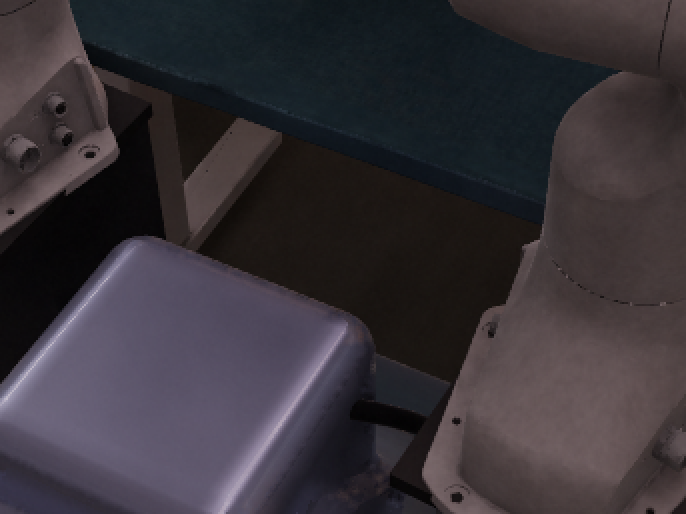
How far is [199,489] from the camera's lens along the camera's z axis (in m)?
0.915

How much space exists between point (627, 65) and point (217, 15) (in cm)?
58.2

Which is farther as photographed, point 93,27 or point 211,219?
point 211,219

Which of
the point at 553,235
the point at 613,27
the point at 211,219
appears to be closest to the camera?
the point at 613,27

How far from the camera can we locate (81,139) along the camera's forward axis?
1.137 m

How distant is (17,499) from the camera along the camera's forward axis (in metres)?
0.981

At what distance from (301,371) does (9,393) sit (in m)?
0.188

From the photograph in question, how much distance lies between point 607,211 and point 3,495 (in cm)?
44.3

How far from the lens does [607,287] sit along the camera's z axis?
2.796 feet

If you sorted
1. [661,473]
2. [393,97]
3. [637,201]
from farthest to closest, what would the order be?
[393,97], [661,473], [637,201]

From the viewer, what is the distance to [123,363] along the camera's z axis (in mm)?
980

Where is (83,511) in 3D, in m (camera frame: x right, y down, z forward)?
(-0.163, 0.159, 0.943)

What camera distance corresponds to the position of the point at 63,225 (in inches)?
45.55

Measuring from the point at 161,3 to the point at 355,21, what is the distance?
16.5 centimetres

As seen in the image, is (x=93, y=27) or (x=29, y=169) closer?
(x=29, y=169)

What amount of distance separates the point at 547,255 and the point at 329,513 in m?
0.242

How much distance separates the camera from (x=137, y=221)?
1256 millimetres

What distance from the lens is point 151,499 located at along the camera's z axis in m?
0.916

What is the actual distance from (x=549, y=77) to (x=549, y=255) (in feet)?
1.152

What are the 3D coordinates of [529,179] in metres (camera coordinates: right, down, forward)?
(0.139, -0.058, 1.127)

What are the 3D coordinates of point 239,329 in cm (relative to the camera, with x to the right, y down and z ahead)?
(-6.9, 4.8, 99.7)

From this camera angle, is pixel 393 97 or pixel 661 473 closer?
pixel 661 473

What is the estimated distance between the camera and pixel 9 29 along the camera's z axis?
104.3 centimetres
